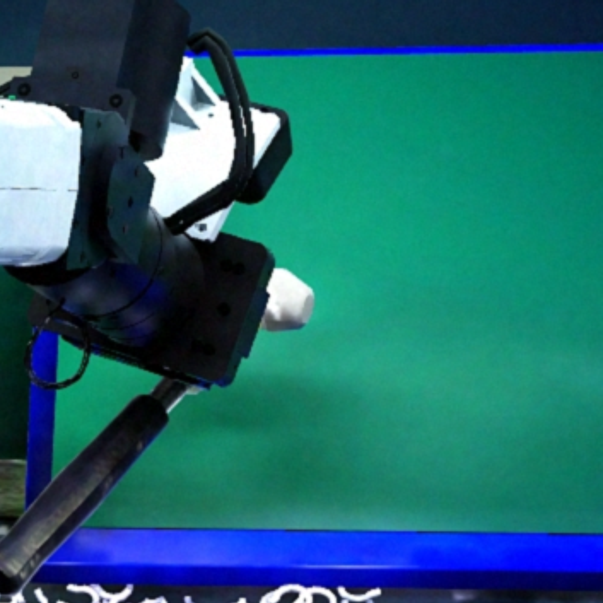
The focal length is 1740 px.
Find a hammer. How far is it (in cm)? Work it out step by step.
Position in the image: (146, 421)
Endpoints: (68, 463), (105, 497)
Apparent span = √((105 − 68)² + (497 − 463)²) = 50 px
Actual span ≈ 2.3 cm
Depth = focal length × actual span ÷ apparent span = 1740 × 2.3 ÷ 50 = 80.0 cm
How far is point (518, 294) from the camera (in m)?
1.004
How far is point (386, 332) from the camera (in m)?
0.985
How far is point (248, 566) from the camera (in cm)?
85.1
